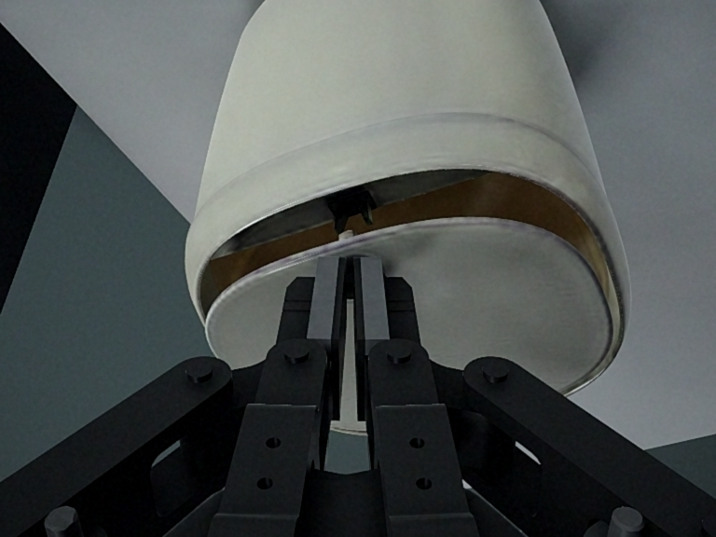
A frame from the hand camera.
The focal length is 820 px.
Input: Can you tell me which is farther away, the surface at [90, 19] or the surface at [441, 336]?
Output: The surface at [90, 19] is deeper.
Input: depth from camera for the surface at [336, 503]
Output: 5.1 inches, roughly.
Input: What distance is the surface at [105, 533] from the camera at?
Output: 5.2 inches.
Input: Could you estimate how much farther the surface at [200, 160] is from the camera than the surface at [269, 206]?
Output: The surface at [200, 160] is 6.4 inches farther back.
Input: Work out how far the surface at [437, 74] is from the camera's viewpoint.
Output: I'd say 8.7 inches.
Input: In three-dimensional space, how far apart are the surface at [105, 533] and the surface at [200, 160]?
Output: Approximately 10.3 inches.
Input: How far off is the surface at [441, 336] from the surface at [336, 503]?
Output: Just about 4.5 inches.
